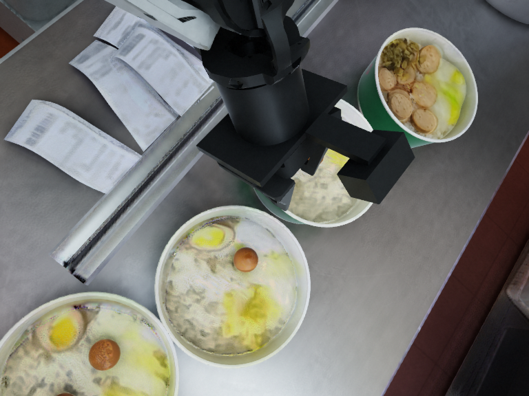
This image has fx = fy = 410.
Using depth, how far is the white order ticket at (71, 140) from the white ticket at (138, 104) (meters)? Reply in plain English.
As the crow flies, the white order ticket at (71, 140) to the white ticket at (138, 104) is 0.086 m.
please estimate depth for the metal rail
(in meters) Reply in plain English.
The camera sees the metal rail at a depth of 0.451 m.
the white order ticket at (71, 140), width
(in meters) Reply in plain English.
The white order ticket at (71, 140) has a width of 0.060 m.
